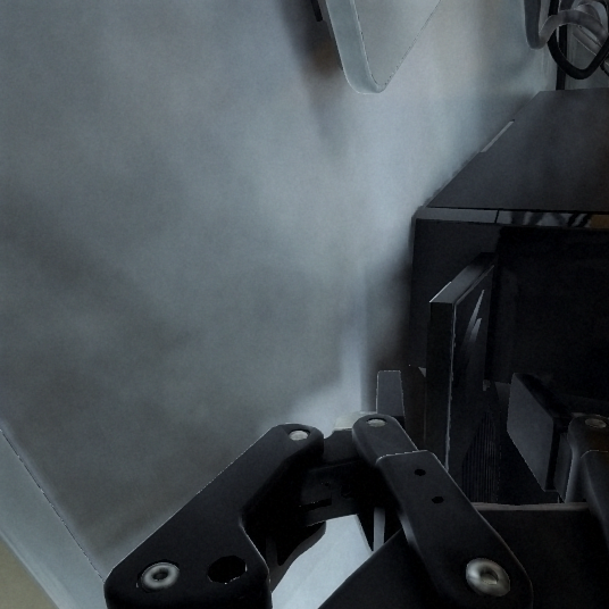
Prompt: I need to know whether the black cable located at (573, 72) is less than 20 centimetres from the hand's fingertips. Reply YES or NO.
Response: NO

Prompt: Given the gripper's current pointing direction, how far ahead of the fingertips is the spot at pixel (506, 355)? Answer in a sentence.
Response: For the fingertips to be even with the spot at pixel (506, 355), the arm must advance 5.4 centimetres.

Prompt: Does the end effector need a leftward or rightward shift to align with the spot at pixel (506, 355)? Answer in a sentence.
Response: To reach the spot at pixel (506, 355), the hand has to go right.

